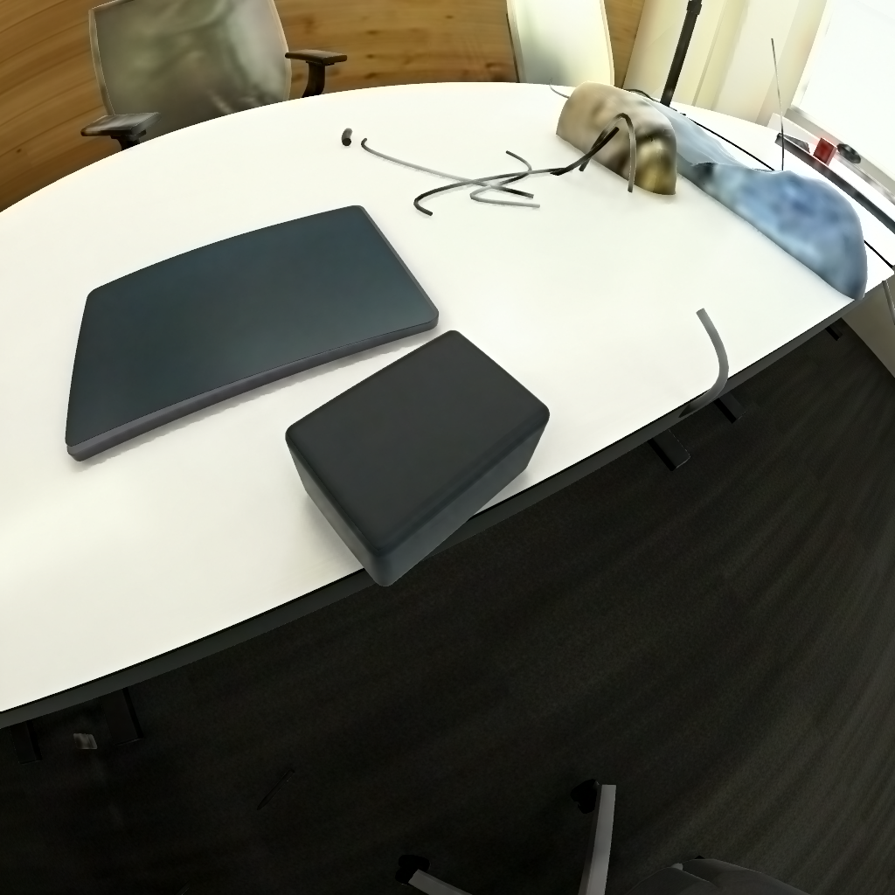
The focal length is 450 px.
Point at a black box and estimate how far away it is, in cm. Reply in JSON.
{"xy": [408, 470], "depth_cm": 15.5}
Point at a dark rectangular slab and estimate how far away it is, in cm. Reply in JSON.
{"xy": [275, 294], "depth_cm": 26.3}
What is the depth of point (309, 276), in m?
0.275
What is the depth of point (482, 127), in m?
0.500
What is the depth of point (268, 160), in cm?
40.9
